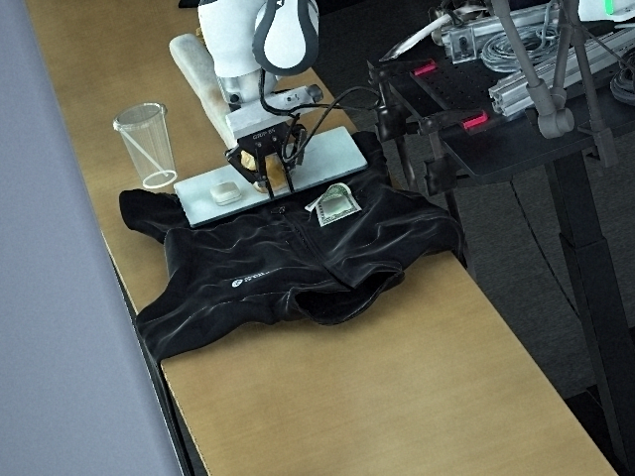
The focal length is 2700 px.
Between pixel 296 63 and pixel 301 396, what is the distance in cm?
55.4

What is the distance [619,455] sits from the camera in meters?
4.53

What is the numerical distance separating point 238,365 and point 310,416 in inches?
8.96

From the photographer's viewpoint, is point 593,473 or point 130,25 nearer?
point 593,473

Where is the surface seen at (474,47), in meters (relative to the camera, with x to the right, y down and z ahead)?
(0.251, -0.305, 4.310)

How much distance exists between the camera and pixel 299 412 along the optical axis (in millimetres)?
3728

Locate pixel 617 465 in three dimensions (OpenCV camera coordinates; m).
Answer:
(0.503, 0.382, 4.533)

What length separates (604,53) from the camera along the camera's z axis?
414.2 cm

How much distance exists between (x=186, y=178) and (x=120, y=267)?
30.2 cm

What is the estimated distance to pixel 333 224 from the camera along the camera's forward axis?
4169 mm

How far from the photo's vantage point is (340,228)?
4159 millimetres

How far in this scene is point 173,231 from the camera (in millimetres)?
4234

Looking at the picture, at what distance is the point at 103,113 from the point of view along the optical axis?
4.93 metres

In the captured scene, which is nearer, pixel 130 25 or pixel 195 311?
pixel 195 311

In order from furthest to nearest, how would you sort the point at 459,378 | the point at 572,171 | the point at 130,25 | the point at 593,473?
the point at 130,25 → the point at 572,171 → the point at 459,378 → the point at 593,473

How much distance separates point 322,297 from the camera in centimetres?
401.3

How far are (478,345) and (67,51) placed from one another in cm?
175.4
